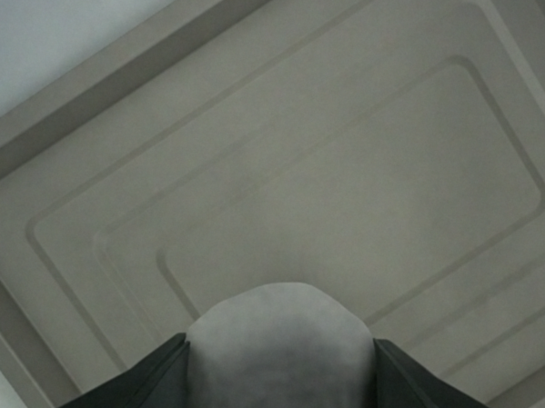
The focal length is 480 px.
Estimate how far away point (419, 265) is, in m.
0.234
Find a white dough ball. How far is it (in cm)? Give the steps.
Pixel: (265, 394)
Endpoints: (186, 387), (376, 382)
Size in the image = sqrt((376 - 186)^2 + (387 - 382)^2) = 190 px
Real size: about 5.2 cm
Distance from the camera = focal length * real size / size in the image = 480 * 5.2 / 190 = 13.1 cm
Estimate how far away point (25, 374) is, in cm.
22.2
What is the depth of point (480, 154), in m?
0.231
